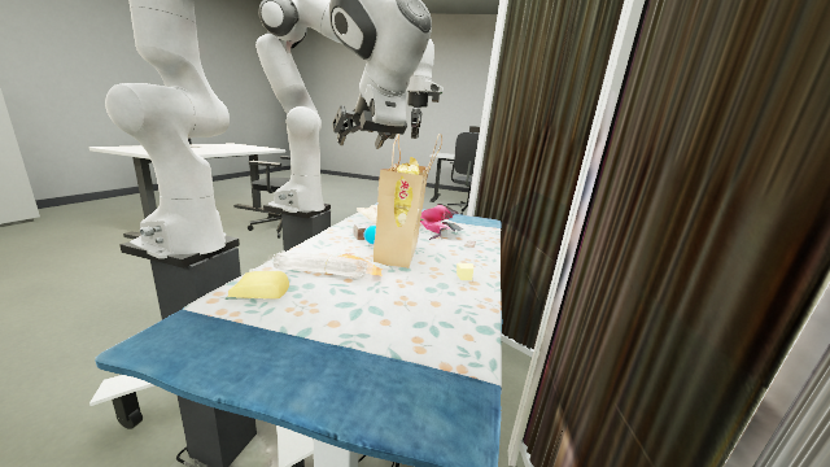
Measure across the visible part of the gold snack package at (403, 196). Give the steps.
Real size ≈ 12.5 cm
Opposite edges: (403, 176), (403, 224)
Size in the image = 224 − 176 = 48 px
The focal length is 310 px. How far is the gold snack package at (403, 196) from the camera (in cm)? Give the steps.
Distance from the camera = focal length × real size ÷ size in the image = 310 × 12.5 ÷ 48 = 80.7 cm
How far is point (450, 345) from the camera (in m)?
0.554
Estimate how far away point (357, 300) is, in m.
0.671
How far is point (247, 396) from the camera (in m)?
0.419
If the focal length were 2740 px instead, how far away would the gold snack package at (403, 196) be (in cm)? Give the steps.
Distance from the camera = focal length × real size ÷ size in the image = 2740 × 12.5 ÷ 48 = 713.5 cm
